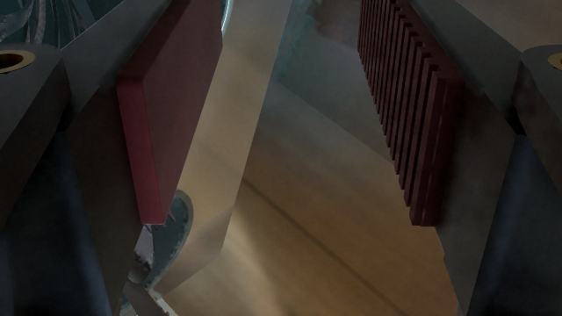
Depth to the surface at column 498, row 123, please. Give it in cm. 4.8
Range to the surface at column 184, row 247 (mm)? 367
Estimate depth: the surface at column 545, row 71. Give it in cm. 4.4
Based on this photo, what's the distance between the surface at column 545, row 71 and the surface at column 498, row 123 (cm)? 0.6
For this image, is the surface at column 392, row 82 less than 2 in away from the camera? No
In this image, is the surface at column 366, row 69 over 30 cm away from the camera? No
